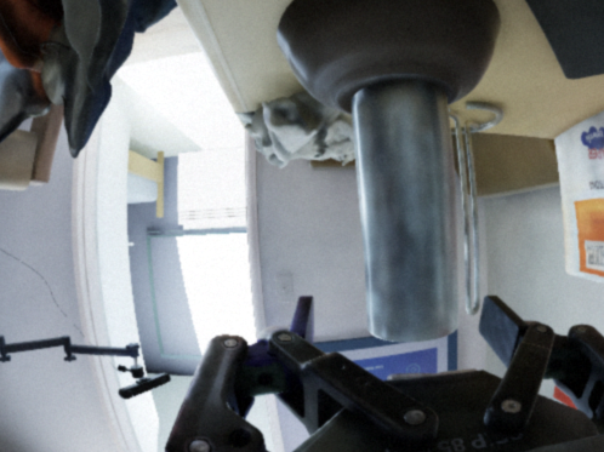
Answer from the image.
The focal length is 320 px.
Where does the steel paper towel holder @ (477,286) sit, left or right, with respect to the gripper? right
Which way to the point at (506,93) from the tool tip, left or right? right
Tool frame: the point at (6,165)'s up/down offset from the tool axis? 3.8 inches up
How far apart are the fingertips and the bowl @ (351,28)? 6.7 inches
is it lined up with the steel tumbler @ (397,305) within 2 inches or not yes
What move in the plane at right angles to the fingers makes the tool tip face the point at (353,49) head-on? 0.9 inches left, 5.9 inches up
how far do the fingers have to go forward to get to the steel tumbler @ (397,305) 1.9 inches
Is the gripper currently to the right of the point at (6,165), so that it must move left? yes
